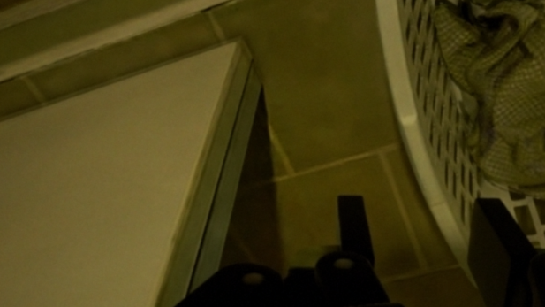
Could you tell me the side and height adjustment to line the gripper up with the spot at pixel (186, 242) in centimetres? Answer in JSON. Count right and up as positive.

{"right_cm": -15.4, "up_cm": -17.6}

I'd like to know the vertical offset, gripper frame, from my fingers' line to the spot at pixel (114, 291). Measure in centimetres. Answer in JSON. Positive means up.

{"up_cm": -19.2}

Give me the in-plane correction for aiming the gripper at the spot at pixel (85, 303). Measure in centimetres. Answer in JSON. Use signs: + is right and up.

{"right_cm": -23.0, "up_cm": -20.2}

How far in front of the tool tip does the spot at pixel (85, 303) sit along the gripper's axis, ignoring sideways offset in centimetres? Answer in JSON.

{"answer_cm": 28.5}

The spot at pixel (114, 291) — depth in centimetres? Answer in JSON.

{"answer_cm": 50.2}

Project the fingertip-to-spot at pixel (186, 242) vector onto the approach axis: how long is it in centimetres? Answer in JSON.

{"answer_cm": 34.1}

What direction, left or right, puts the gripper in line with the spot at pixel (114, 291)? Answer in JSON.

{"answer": "left"}

